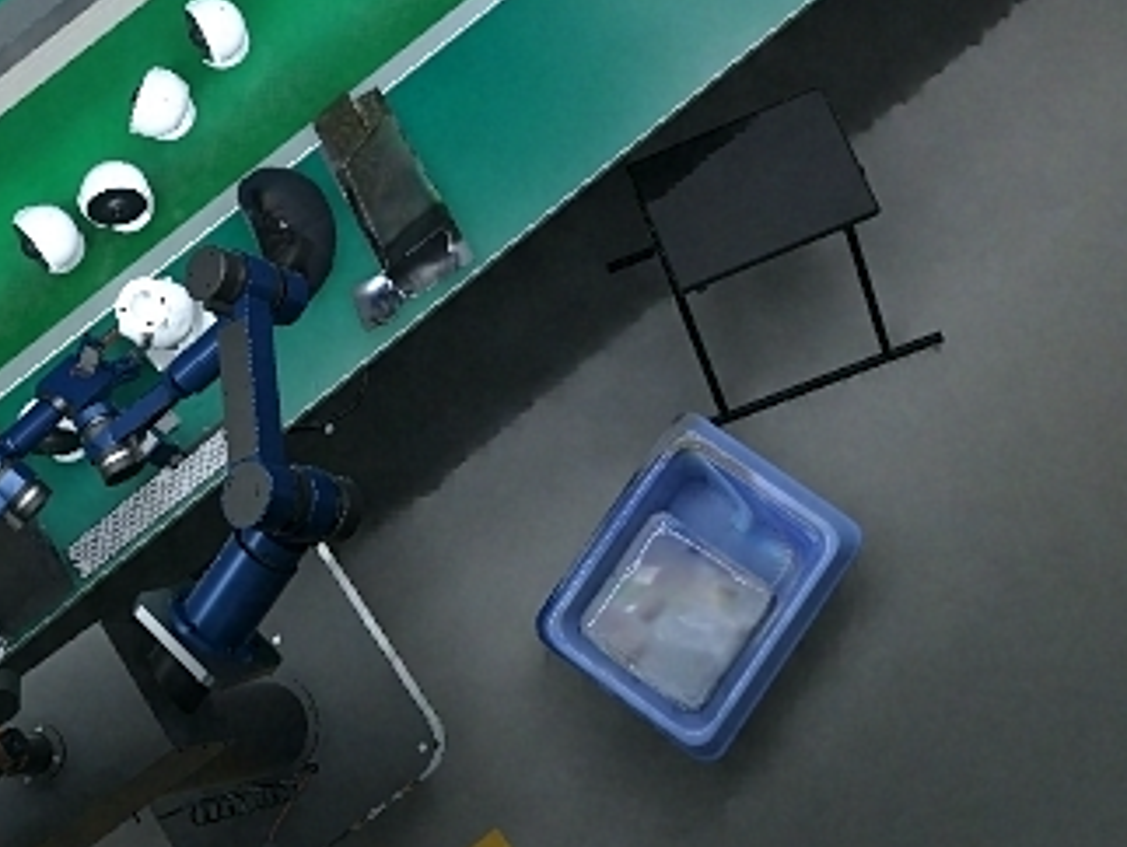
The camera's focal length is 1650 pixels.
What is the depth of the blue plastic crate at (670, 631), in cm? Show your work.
Physical span ≈ 51.4 cm
Edge pixels: (619, 700), (777, 469)
Span in the image = √((777 − 619)² + (700 − 469)²) = 280 px
Distance = focal length × physical span / span in the image = 1650 × 51.4 / 280 = 302.9 cm
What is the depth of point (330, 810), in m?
2.818
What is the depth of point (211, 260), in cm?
206.9
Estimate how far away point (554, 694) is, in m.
3.187
